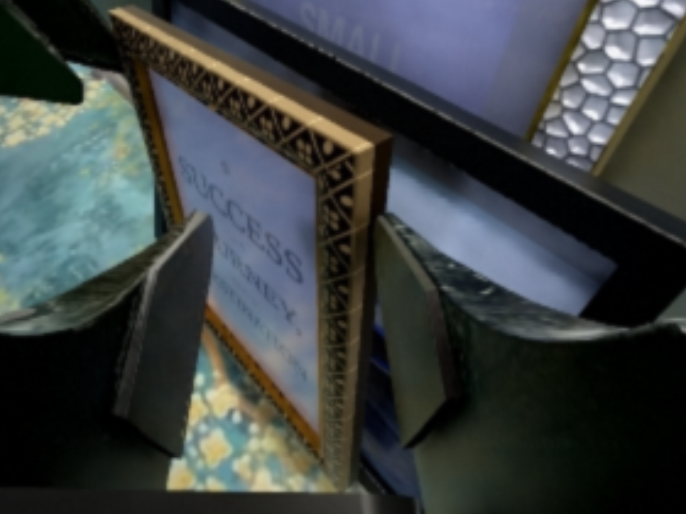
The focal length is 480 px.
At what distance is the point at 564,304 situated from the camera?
18.7cm

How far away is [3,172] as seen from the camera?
1.583 feet

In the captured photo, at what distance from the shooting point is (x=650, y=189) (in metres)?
0.198

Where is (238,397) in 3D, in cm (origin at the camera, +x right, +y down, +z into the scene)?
(-8.4, 10.0, 35.4)

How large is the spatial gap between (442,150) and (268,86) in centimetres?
7.3

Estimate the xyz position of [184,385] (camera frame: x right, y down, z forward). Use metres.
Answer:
(-0.042, 0.031, 0.119)

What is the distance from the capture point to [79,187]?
1.549 feet

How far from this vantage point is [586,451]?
0.169ft

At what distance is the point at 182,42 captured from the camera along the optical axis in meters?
0.187

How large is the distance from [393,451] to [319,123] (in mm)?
218

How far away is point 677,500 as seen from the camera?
0.133 ft

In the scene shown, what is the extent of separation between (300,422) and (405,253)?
0.728 feet

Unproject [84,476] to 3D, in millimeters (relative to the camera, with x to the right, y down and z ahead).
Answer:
(-40, 32, 70)

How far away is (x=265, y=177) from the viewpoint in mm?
190

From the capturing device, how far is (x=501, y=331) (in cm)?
6.8
